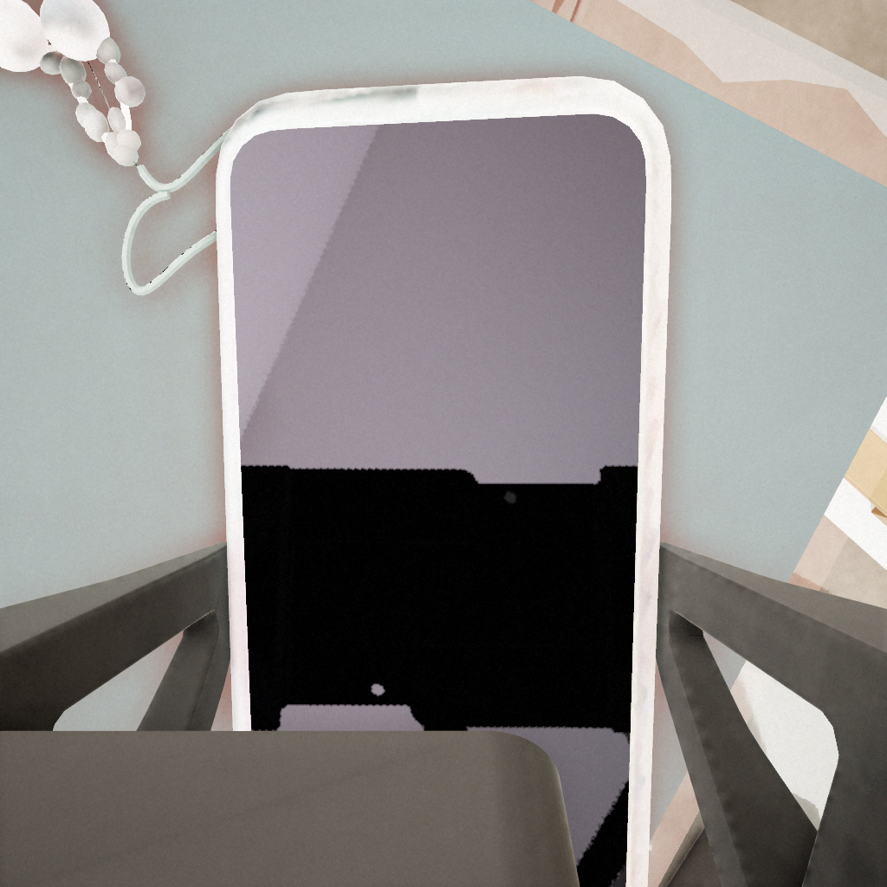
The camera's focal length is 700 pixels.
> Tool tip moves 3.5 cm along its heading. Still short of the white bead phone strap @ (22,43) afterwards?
No.
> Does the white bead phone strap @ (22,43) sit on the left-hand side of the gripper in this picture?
Yes.
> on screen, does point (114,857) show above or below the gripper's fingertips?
Below.
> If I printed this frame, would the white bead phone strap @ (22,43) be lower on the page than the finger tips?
No.
